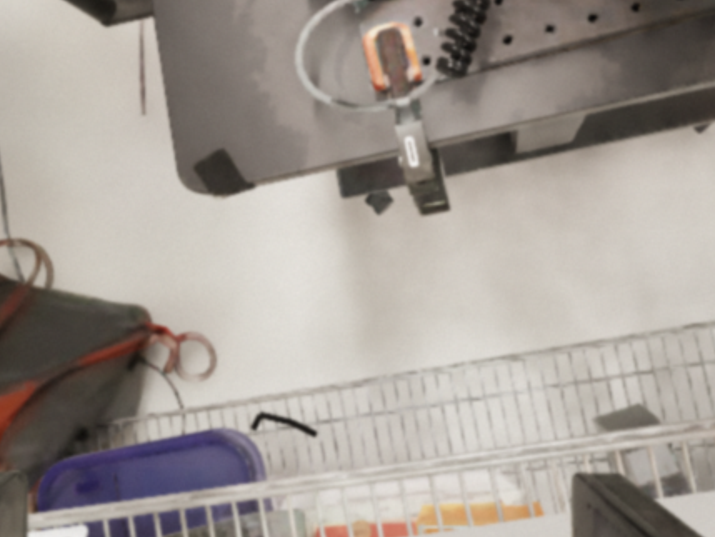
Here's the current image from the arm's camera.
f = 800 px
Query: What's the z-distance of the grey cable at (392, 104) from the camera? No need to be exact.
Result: ~47 cm.
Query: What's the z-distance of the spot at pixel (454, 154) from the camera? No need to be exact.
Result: ~117 cm.
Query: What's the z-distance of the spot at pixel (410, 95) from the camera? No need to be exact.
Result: ~47 cm.
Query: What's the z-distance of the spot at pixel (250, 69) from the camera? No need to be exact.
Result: ~53 cm.
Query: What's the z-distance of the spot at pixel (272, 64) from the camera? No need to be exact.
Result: ~53 cm.
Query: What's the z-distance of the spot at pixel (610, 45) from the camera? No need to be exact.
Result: ~49 cm.
